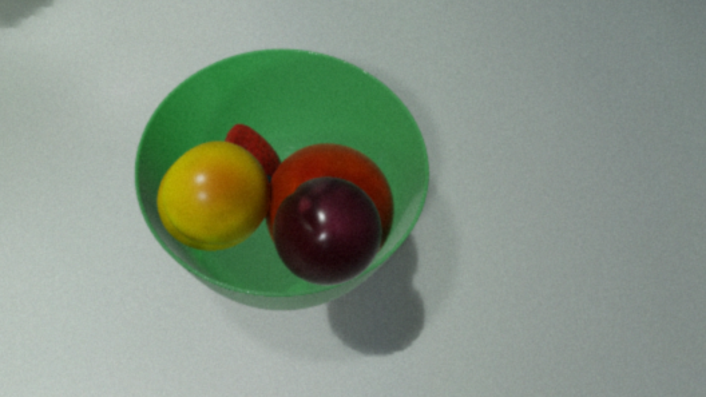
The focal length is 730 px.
Q: Distance from camera: which is greater, the yellow fruit at (198,201) or the spot at pixel (388,328)?
A: the spot at pixel (388,328)
Q: The dark red plum at (328,251) and the spot at pixel (574,23): which of them is farther from the lens?
A: the spot at pixel (574,23)
Q: I'd like the distance from the camera to the spot at pixel (654,138). Use centimetres.
A: 50.5 cm
Q: Depth to the spot at pixel (381,74), please. Use centimetres.
A: 51.6 cm
Q: How much distance separates the camera from the spot at pixel (142,16)? Use centimetres.
A: 52.8 cm
Q: Length of the straight line joining the dark red plum at (328,251) and the yellow fruit at (198,201)? Use centimetres.
A: 7.4 cm
